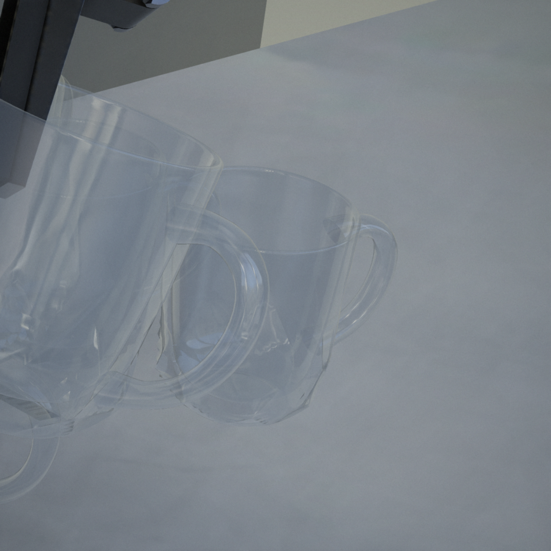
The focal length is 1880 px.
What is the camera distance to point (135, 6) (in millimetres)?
507

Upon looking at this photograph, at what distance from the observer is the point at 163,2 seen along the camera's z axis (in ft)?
1.652

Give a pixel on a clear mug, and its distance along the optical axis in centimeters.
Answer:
(112,232), 47.9 centimeters

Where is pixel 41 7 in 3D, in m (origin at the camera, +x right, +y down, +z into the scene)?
(-0.062, -0.071, 0.496)

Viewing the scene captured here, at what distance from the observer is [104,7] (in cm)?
51.3

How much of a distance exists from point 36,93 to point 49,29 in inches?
0.71

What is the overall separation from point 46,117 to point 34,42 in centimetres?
2.0

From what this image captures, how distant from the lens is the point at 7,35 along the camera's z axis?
508 mm

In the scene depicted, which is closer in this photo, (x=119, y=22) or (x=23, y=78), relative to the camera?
(x=23, y=78)

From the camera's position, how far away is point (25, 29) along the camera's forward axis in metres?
0.494

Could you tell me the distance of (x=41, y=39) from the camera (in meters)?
0.495

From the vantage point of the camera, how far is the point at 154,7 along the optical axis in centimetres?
50.6

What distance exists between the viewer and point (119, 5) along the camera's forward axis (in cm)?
50.9

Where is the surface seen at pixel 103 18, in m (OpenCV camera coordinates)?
(-0.048, -0.072, 0.523)

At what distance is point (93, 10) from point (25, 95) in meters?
0.040

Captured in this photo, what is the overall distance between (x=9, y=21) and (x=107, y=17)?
2.9 cm
